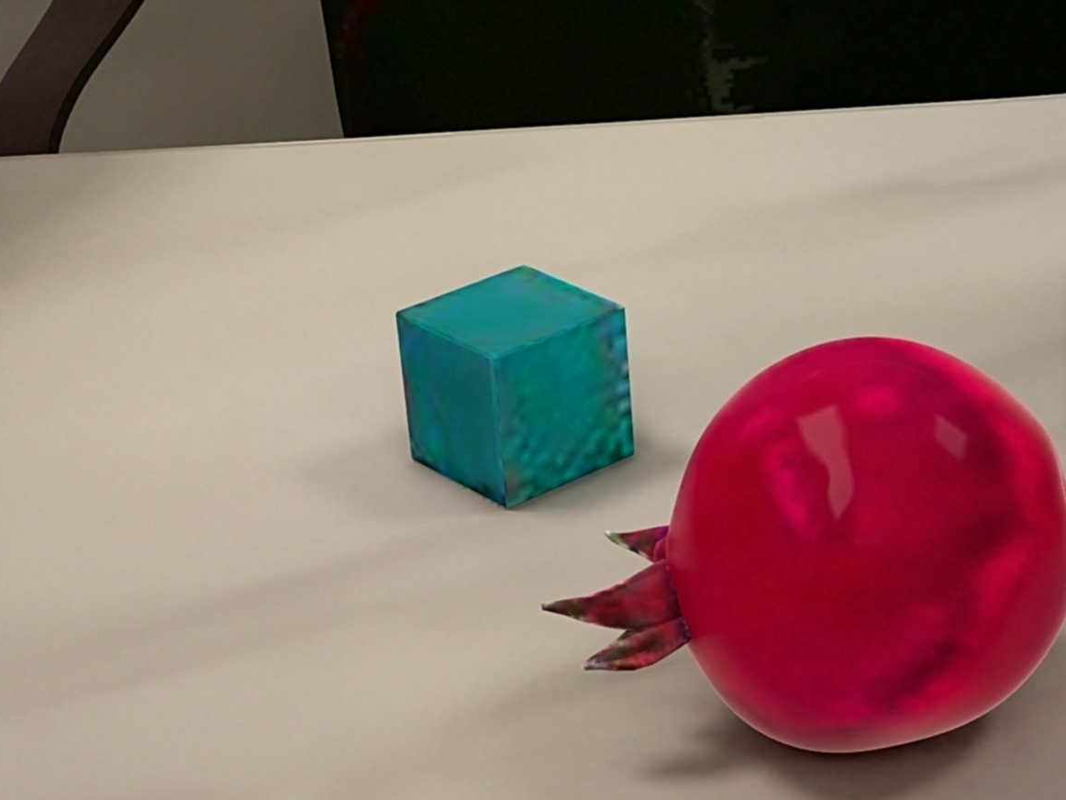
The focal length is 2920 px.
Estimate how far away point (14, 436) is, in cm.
76.6
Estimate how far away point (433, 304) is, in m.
0.72
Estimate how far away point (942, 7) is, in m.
1.45
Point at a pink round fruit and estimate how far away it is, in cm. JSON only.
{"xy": [864, 579], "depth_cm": 54.7}
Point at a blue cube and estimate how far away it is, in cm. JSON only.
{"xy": [517, 385], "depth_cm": 69.2}
